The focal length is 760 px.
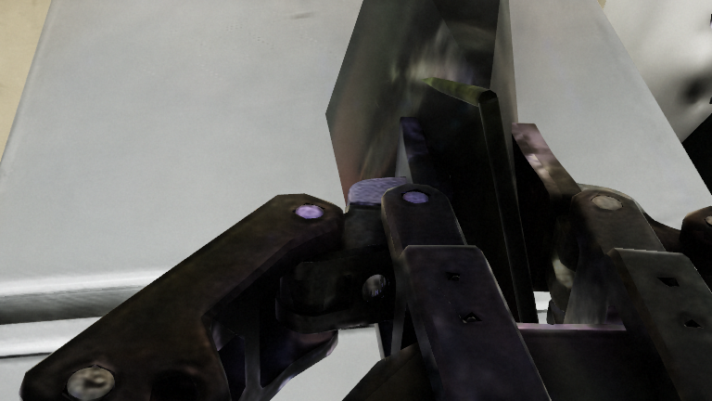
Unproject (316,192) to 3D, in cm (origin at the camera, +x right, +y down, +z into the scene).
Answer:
(-2.1, -0.4, 39.9)

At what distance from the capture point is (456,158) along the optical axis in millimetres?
147

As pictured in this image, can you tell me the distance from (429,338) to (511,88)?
0.104m

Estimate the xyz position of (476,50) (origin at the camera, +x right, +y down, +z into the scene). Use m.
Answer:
(0.024, -0.029, 0.149)

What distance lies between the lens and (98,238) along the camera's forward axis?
37.6 cm

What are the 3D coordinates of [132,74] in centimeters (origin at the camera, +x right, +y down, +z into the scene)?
(-13.7, -7.7, 46.5)

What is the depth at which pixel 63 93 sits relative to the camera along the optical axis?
452 millimetres

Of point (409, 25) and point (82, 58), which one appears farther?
point (82, 58)

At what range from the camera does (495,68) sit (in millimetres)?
150

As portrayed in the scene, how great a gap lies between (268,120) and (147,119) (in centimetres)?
6.9

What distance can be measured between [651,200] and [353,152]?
0.238 m

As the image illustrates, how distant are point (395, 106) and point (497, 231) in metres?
0.052

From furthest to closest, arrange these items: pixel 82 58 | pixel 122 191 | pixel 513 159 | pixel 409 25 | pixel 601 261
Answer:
1. pixel 82 58
2. pixel 122 191
3. pixel 409 25
4. pixel 513 159
5. pixel 601 261

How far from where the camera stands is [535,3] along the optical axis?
1.728ft

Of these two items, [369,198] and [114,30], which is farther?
[114,30]

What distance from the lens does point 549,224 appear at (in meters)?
0.140

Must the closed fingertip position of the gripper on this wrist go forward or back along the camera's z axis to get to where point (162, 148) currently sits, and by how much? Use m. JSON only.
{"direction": "forward", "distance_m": 0.246}

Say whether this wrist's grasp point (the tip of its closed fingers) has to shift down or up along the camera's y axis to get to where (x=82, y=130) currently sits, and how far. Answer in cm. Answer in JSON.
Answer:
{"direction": "up", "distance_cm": 3.1}

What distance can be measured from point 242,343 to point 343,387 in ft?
0.738

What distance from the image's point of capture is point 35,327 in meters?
0.340

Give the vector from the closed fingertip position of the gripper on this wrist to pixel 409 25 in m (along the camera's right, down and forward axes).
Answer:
(-0.012, -0.033, 0.008)

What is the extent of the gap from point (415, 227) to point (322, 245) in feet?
0.049

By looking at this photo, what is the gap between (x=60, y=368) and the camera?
0.286ft

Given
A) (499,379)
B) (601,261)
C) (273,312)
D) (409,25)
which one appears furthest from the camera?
(409,25)

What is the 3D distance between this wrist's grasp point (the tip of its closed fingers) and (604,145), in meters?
0.279

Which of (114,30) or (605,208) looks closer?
(605,208)

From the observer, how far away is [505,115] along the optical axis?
0.513 ft
